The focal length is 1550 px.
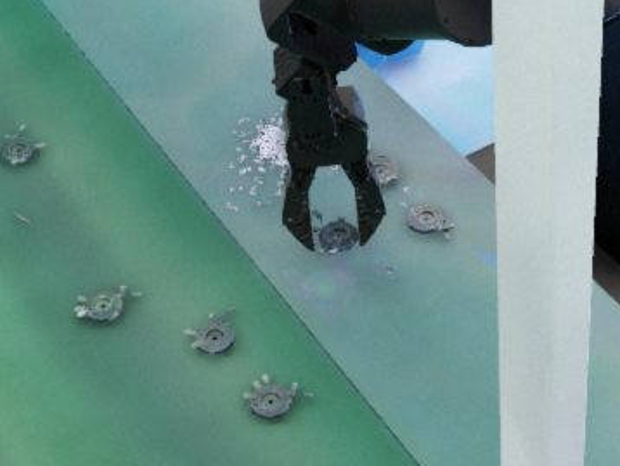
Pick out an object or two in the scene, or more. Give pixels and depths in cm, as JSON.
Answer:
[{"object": "green conveyor belt", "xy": [92, 451], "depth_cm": 150.2}]

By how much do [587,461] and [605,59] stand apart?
0.690 meters

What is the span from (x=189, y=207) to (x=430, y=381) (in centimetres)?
37.5

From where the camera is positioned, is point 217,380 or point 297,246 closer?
point 217,380

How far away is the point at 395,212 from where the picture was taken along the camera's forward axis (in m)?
1.705

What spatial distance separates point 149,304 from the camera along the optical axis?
1638 mm

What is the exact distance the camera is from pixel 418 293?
1.615 meters

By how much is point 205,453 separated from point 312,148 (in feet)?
1.021

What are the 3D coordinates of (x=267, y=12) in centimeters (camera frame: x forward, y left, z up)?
(137.3, 3.8, 19.4)

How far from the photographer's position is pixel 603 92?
2.009m

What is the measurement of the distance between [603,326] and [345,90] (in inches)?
13.77

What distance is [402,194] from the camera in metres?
1.723

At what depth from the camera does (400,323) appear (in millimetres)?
1587

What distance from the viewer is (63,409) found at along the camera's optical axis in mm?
1543

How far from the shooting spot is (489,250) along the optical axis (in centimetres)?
165.1

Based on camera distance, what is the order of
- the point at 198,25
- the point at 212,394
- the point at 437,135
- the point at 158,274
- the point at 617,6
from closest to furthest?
the point at 617,6
the point at 212,394
the point at 158,274
the point at 437,135
the point at 198,25

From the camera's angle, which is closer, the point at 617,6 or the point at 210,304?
the point at 617,6

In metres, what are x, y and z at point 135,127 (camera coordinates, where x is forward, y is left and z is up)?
(1.849, 0.208, 0.126)
